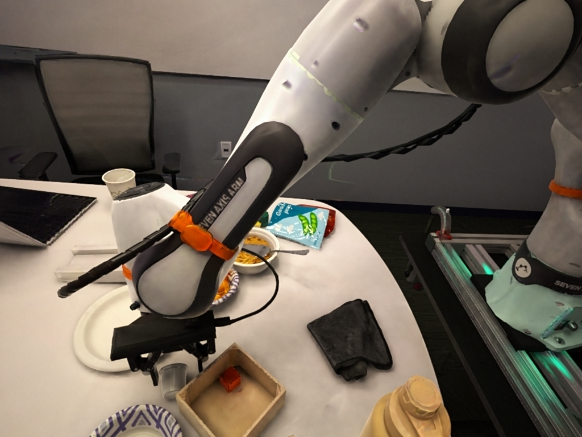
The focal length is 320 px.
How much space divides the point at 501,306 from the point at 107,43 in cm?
213.3

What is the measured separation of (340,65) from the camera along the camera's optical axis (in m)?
0.297

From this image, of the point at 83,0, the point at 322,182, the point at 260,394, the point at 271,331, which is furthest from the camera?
the point at 322,182

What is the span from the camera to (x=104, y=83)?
5.217 feet

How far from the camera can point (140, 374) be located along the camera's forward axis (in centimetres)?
61.2

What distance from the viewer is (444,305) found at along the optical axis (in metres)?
0.685

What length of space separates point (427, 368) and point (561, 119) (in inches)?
20.15

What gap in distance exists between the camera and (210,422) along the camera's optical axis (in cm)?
55.2

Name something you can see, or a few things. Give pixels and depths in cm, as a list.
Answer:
- laptop (31,220): 92.6 cm
- blue snack bag (285,219): 99.0 cm
- black towel (354,342): 64.8 cm
- small white cup (171,374): 57.2 cm
- chair (106,118): 164.2 cm
- metal utensil (264,251): 84.7 cm

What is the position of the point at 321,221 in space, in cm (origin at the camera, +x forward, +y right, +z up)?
(97.3, 9.2, -0.8)

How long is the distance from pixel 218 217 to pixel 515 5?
297 mm

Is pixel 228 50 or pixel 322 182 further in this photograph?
pixel 322 182

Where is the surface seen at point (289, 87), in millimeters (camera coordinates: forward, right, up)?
(315, -2, 128)

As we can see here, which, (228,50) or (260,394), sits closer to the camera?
(260,394)

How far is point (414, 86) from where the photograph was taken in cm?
193.8

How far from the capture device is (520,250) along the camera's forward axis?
0.575 metres

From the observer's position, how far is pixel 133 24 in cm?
171.2

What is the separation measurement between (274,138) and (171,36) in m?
1.826
